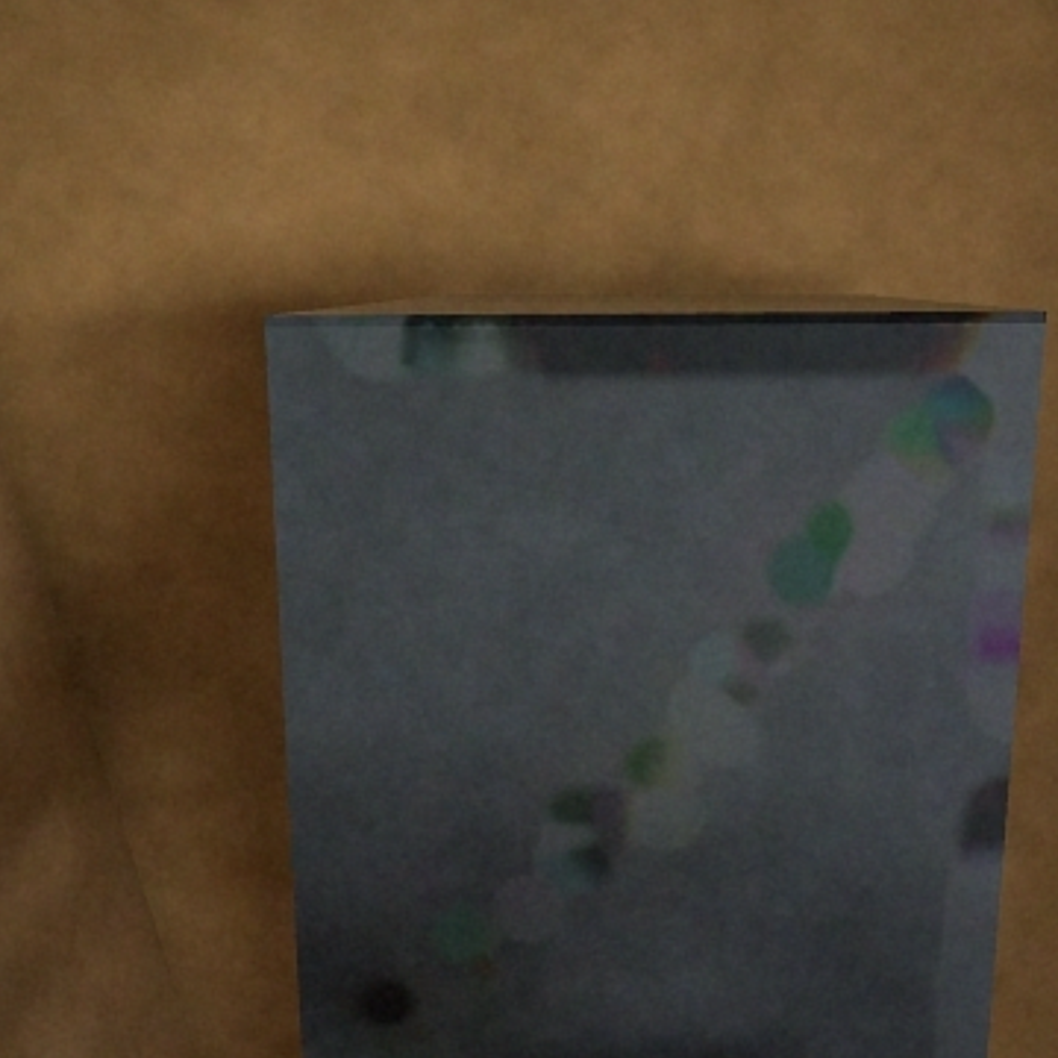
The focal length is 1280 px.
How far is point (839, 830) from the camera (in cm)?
12.6
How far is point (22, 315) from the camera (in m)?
0.215
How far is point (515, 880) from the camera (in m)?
0.129
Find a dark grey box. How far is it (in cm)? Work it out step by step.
Location: (789, 765)
Edge pixels: (293, 913), (998, 913)
Span in the image = 998 - 293 = 705 px
Physical span ≈ 7.1 cm
Depth = focal length × physical span / span in the image = 1280 × 7.1 / 705 = 12.9 cm
